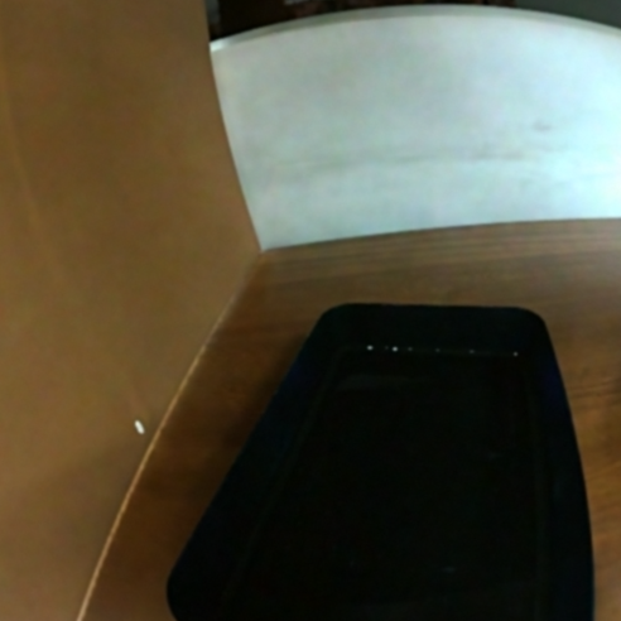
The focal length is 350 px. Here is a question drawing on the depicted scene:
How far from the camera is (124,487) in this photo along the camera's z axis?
0.213m

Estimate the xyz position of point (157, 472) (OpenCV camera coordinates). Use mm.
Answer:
(-120, 124, 232)

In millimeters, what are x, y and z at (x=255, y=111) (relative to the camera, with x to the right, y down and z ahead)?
(-90, -311, 485)

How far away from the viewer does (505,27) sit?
1.166ft

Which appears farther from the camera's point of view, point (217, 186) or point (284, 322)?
point (217, 186)

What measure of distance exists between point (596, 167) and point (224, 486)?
715 mm

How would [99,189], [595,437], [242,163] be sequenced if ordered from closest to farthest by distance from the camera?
[595,437] < [99,189] < [242,163]

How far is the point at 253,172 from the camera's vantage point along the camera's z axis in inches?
21.20

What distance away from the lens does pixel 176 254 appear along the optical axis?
1.136 feet

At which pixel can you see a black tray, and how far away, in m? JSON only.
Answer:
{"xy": [398, 486], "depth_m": 0.188}

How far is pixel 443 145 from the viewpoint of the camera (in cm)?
48.0

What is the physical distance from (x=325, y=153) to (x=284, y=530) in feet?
1.653

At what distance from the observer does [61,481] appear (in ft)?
0.533

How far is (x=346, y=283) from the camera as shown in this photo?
436mm

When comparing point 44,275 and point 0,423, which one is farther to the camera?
point 44,275

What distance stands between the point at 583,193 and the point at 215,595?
2.419ft

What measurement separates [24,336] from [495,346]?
34.3 cm

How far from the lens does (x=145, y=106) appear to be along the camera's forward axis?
0.961 feet
